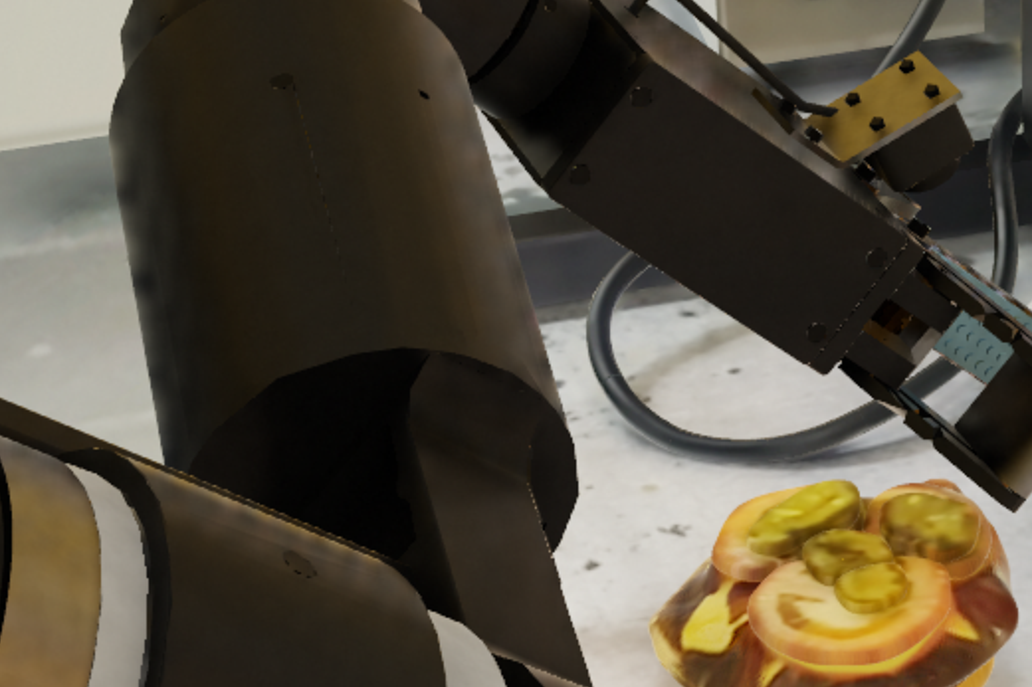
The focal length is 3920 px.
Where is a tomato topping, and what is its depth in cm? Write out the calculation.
Position in the image: (789, 600)
Opposite edges: (748, 616), (950, 608)
Apparent span = sqrt((950 - 748)**2 + (616 - 608)**2) = 202 px
True span ~ 6.6 cm
Depth = focal length * true span / apparent span = 3920 * 6.6 / 202 = 128.1 cm
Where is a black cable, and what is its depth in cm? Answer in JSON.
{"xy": [613, 284], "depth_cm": 151.2}
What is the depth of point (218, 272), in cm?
64.3
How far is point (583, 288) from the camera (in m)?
1.567
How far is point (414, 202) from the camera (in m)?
0.651
